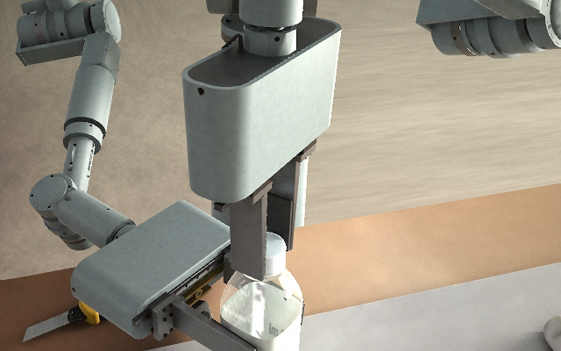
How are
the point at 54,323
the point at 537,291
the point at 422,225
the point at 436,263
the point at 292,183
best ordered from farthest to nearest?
the point at 422,225, the point at 436,263, the point at 537,291, the point at 54,323, the point at 292,183

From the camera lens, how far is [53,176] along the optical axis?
0.709 m

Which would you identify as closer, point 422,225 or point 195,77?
point 195,77

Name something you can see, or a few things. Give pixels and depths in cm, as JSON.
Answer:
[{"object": "yellow black utility knife", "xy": [74, 316], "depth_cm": 70.2}]

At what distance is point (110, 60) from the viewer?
2.852 feet

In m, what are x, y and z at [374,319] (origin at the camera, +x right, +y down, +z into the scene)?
(0.107, 0.164, 0.708)

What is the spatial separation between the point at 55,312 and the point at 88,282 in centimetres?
18.4

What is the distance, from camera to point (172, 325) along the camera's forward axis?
0.574 metres

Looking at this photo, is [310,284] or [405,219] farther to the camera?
[405,219]

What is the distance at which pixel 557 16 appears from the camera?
56.5 cm

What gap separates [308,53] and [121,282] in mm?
280

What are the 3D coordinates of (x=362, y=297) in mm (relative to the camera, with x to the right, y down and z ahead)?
(101, 149, 766)

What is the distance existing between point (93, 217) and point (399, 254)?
0.408 meters

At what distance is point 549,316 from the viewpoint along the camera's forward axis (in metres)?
0.725

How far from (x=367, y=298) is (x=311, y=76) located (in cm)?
39.6

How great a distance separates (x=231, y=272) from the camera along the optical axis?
0.618 m

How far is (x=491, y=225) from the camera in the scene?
35.56 inches

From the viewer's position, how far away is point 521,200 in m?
0.963
